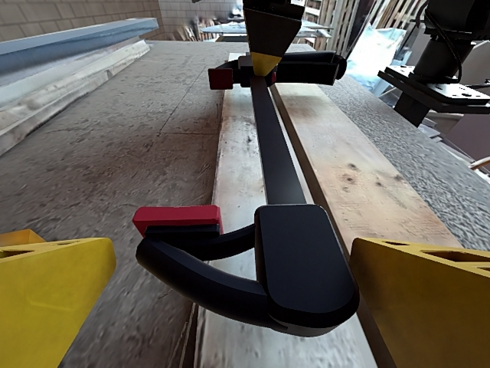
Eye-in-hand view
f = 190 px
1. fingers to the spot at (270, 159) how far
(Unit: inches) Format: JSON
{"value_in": 2.6}
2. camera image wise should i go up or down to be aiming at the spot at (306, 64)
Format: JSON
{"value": "up"}
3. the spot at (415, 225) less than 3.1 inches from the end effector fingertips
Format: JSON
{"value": false}
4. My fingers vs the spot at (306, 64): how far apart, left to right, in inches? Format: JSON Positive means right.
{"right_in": 3.5}
